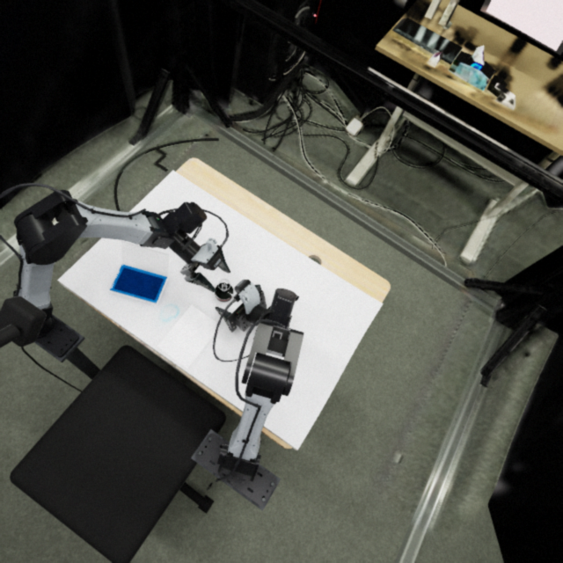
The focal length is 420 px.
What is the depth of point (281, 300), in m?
1.037
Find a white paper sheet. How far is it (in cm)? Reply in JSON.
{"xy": [195, 339], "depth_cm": 114.3}
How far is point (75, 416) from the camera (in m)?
1.184
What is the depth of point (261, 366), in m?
0.758
